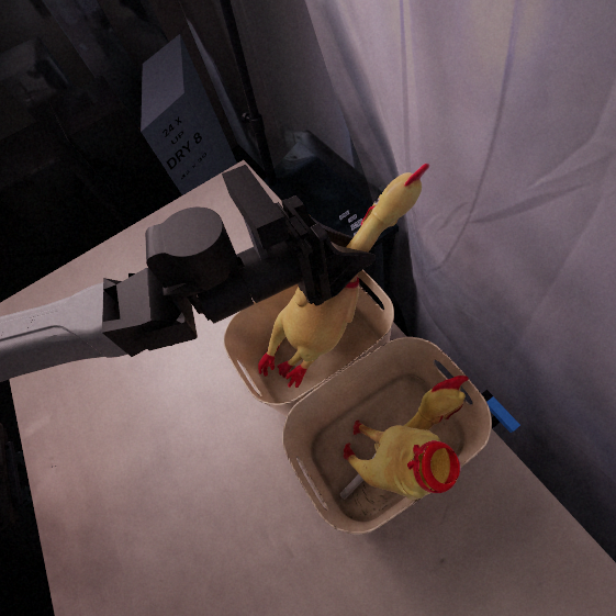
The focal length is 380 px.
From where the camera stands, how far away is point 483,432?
466 millimetres

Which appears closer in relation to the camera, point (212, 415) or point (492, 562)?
point (492, 562)

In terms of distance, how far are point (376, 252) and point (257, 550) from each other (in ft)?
2.525

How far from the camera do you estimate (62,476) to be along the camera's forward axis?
2.235 ft

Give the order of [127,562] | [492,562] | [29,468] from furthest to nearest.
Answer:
[29,468] → [127,562] → [492,562]

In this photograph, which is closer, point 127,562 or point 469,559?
point 469,559

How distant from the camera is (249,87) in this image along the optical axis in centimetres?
87.7

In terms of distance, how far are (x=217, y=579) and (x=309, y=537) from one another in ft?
0.475

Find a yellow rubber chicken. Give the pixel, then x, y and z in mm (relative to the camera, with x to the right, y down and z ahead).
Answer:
(324, 335), at (21, 34, 476)

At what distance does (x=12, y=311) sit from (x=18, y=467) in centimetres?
37.9

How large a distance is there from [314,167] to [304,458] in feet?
2.836

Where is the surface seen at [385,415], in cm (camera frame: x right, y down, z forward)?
(12.9, 17.6, 61.4)

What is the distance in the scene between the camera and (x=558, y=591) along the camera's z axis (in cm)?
47.1

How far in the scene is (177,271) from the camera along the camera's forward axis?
335 mm

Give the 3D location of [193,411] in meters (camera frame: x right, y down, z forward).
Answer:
(-0.207, 0.187, 0.691)

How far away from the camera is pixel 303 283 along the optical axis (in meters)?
0.402

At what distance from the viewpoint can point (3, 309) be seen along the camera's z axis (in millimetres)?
914

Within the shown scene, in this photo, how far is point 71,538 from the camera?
62.6 cm
